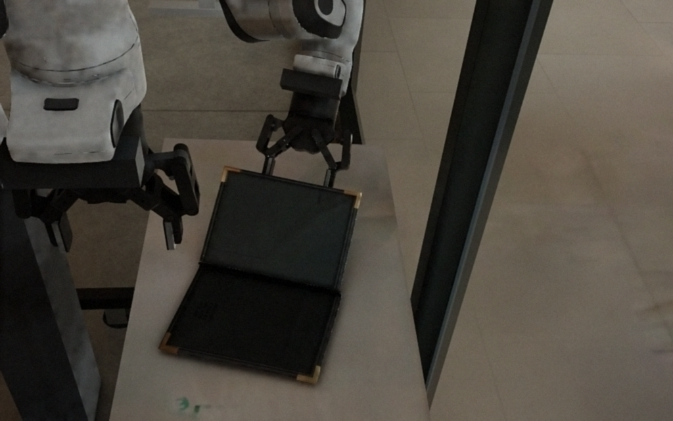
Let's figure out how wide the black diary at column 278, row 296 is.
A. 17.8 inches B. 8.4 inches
B
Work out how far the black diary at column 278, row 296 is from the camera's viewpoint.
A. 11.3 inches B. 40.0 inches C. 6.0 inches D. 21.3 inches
B
